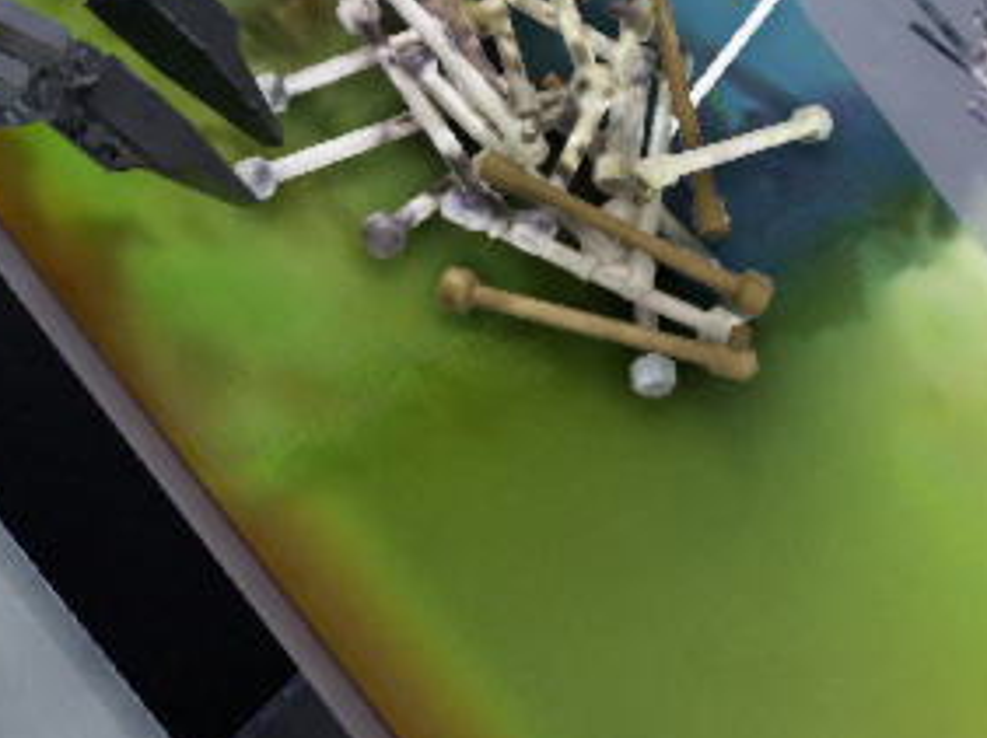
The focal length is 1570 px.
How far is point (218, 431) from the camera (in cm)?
38.7
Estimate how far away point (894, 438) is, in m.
0.418
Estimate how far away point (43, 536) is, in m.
1.196
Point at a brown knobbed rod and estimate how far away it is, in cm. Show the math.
Location: (453, 288)
Edges: (441, 279), (755, 356)
Size in pixels = √((755 − 441)² + (356 − 279)²) = 323 px
Real size ≈ 8.2 cm
Distance from the camera = focal length × real size ÷ size in pixels = 1570 × 8.2 ÷ 323 = 39.9 cm
